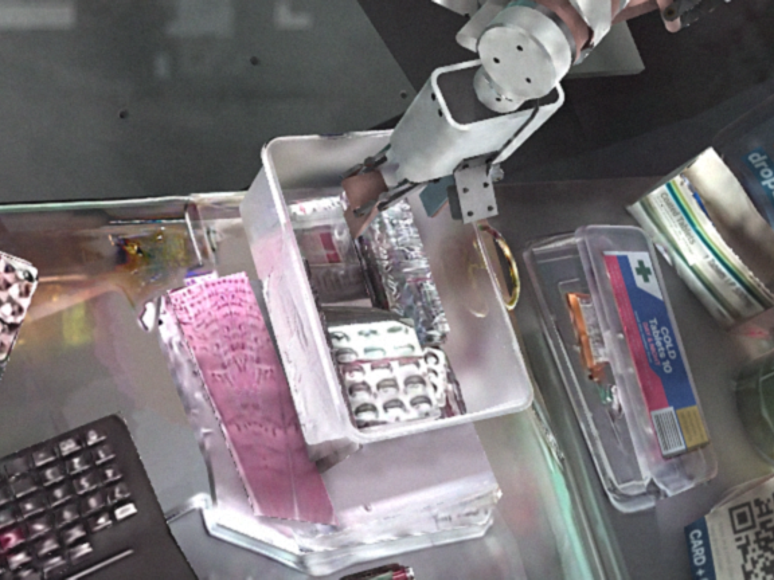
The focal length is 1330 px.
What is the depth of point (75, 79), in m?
1.401
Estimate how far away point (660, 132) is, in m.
2.162
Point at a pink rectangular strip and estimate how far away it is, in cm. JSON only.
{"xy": [289, 492], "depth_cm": 93.5}
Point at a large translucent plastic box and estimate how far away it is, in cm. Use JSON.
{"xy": [304, 348], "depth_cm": 93.3}
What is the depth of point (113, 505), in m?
0.871
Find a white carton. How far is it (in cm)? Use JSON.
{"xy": [711, 257], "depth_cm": 118.3}
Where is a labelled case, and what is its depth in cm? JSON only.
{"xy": [645, 343], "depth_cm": 112.9}
